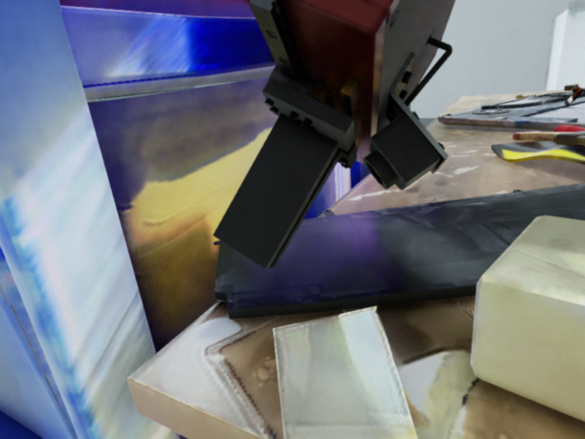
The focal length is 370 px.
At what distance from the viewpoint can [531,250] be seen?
4.84 inches

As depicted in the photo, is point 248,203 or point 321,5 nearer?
point 321,5

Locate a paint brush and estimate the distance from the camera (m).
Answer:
(572,136), 0.327 m

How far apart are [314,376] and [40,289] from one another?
0.10 metres

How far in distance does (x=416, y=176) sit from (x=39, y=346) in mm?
184

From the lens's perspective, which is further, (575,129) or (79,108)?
(575,129)

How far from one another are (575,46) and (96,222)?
1.94m

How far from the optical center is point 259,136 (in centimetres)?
33.5

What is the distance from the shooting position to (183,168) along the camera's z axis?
25.3cm

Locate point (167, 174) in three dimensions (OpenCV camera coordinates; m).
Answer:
(-0.081, -0.029, 0.239)

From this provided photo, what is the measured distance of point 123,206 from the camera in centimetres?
20.8

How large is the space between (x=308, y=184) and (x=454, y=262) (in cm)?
8.7

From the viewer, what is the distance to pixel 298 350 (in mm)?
144

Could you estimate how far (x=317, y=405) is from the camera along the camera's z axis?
12.0cm

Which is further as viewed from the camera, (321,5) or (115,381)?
(115,381)

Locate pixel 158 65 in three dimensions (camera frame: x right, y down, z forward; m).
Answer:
(-0.060, -0.069, 0.165)

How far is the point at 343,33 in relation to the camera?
0.10 metres

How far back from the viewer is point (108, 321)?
0.15 m
